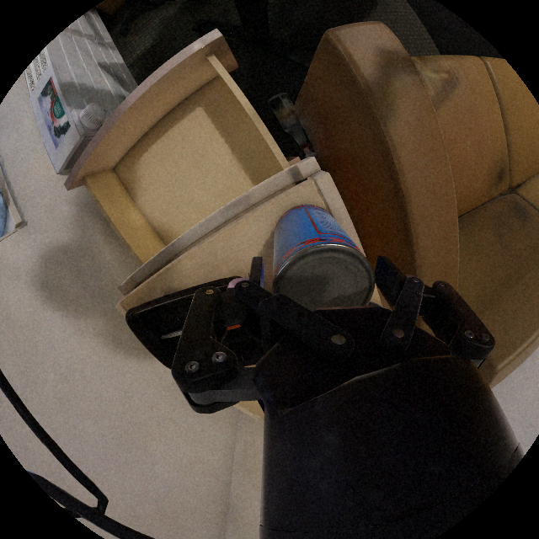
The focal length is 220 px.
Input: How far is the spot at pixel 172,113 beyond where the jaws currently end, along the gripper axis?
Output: about 26.4 cm
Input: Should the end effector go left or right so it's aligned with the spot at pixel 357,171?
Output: right
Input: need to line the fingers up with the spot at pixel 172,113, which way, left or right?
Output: left
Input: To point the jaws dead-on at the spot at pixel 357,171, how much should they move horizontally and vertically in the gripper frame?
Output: 13.2 cm right, then 6.7 cm up
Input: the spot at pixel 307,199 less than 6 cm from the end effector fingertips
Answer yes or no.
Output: no
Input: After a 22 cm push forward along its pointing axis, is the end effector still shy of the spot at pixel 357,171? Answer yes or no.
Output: yes
